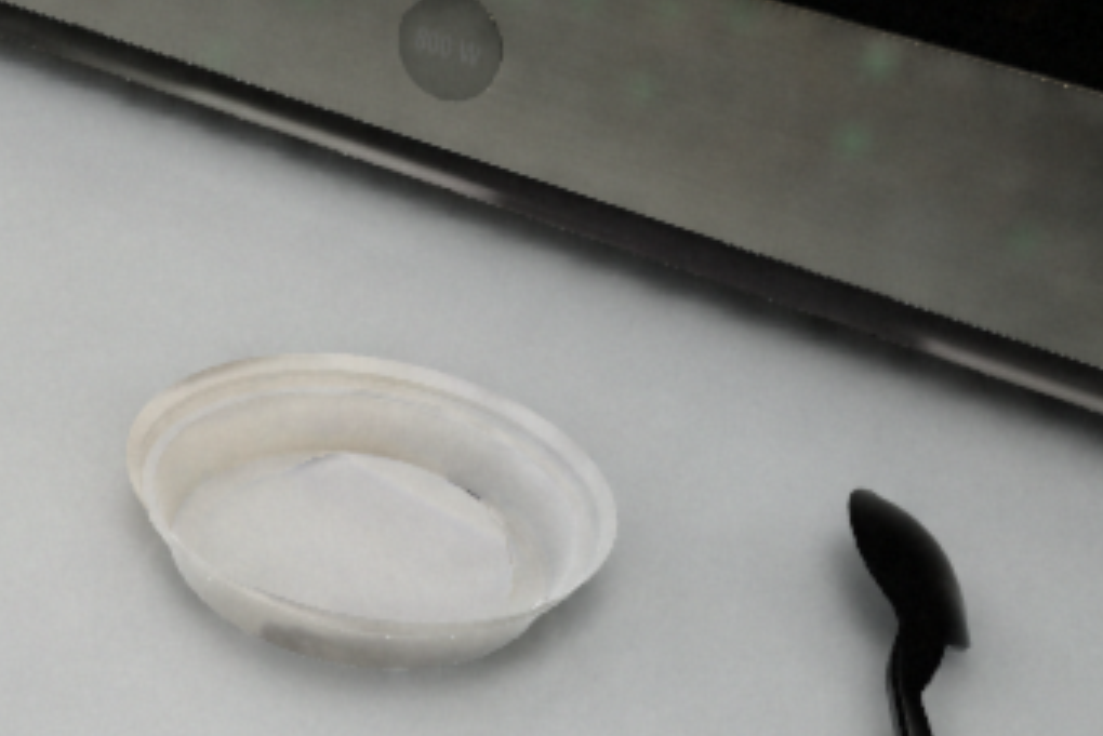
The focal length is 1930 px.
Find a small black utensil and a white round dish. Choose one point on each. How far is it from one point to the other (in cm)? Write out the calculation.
Small black utensil: at (906, 552), depth ≈ 36.8 cm
White round dish: at (381, 474), depth ≈ 39.2 cm
Difference across the image ≈ 10.0 cm
Depth difference = 39.2 - 36.8 = 2.4 cm
Distance = √(difference across the image² + depth difference²) = √(10.0² + 2.4²) = 10.3 cm
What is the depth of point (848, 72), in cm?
44.9
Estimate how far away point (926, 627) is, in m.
0.358
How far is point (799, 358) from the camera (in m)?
0.481
